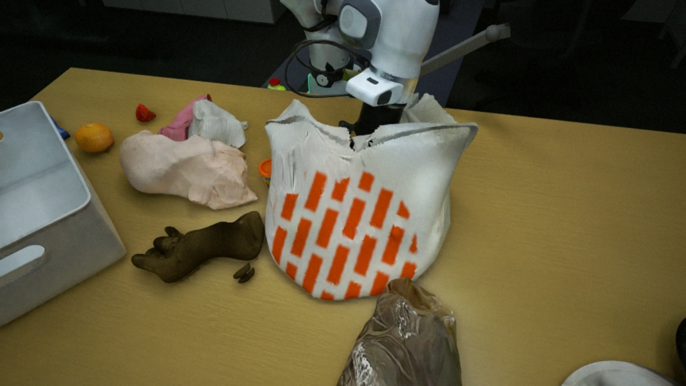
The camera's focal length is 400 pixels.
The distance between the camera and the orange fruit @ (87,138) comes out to 91.5 cm.
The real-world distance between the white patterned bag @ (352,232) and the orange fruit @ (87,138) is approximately 67.2 cm.
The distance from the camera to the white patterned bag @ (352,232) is 67.1 cm.
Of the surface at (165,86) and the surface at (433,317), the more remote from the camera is the surface at (165,86).
